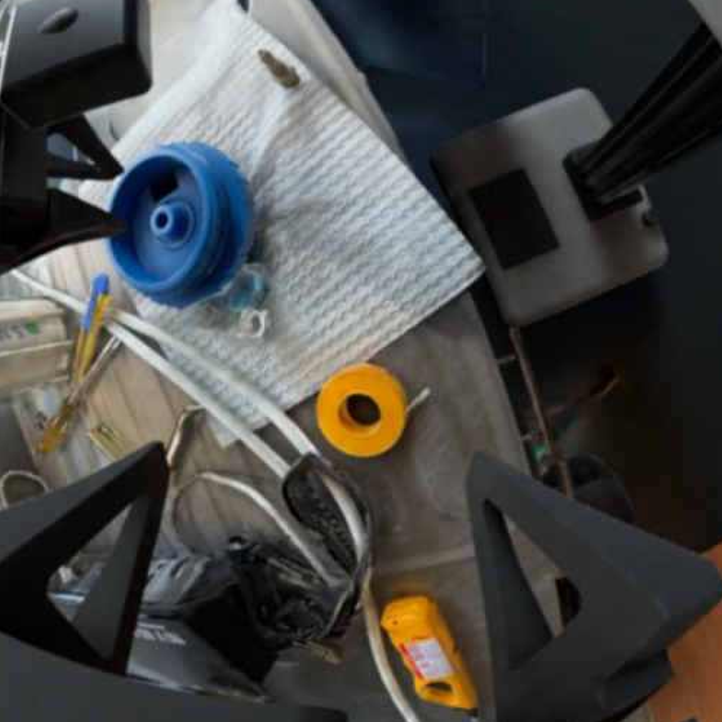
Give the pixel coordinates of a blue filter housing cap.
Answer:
(175, 224)

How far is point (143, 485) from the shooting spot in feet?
0.294

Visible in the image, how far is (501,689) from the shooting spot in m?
0.076

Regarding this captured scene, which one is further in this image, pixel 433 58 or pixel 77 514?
pixel 433 58

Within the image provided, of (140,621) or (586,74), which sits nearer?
(140,621)

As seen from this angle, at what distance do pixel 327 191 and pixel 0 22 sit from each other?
26.70 inches

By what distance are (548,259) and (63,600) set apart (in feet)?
3.326

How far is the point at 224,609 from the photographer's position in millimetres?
263

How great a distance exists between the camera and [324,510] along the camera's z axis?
0.255 metres

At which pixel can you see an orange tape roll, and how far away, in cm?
(361,445), 23.7 cm

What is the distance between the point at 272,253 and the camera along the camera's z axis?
0.802ft

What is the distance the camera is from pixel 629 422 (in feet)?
3.399

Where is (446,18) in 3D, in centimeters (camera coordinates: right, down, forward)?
(20.1, -66.5, 59.8)

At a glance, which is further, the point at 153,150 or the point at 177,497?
the point at 177,497

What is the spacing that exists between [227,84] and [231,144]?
0.049 metres

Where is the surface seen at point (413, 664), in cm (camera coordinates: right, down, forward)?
(4.9, 23.3, 25.5)

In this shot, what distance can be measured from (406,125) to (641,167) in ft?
2.469

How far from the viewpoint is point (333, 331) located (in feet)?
0.800

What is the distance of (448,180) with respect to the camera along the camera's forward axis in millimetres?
881
